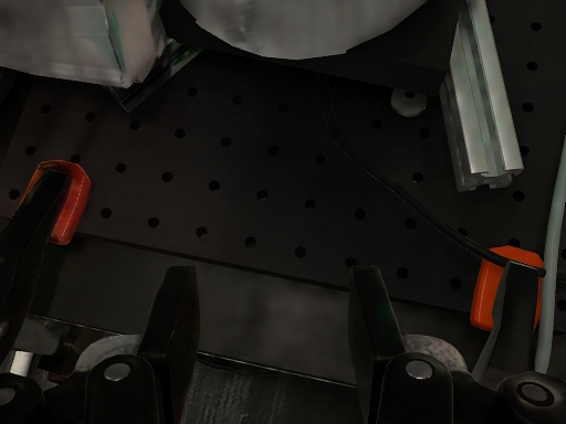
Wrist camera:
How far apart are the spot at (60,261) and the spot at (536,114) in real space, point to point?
26.2 centimeters

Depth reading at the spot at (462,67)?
28.5 centimeters

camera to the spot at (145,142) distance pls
30.8 centimeters

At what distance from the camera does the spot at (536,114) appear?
30.5 centimeters

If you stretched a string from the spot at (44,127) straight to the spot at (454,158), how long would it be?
21.7 centimeters

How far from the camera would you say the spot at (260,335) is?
28.8 centimeters

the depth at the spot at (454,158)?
29.1 centimeters

